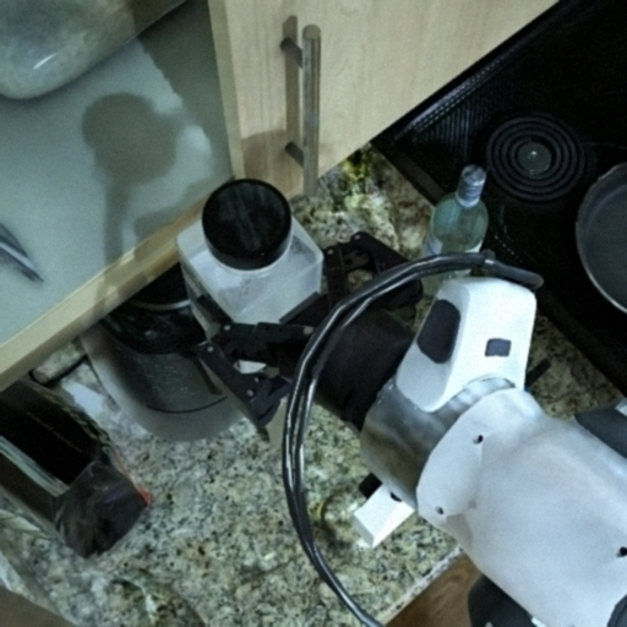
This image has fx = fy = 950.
sensor-to-clear glass bottle @ (463, 224) distance (centimetres):
124
depth order the black package @ (36, 473) vs the surface at (450, 361) - farther:
black package @ (36, 473)
foreground pick, the air fryer @ (227, 418) vs the scissors @ (15, 254):
scissors
greater camera distance (the surface at (590, 81), the surface at (63, 403)):
surface at (590, 81)
more distant: the surface at (573, 136) or the surface at (303, 614):
surface at (573, 136)
the surface at (380, 561) z distance from camera (centimetres):
129
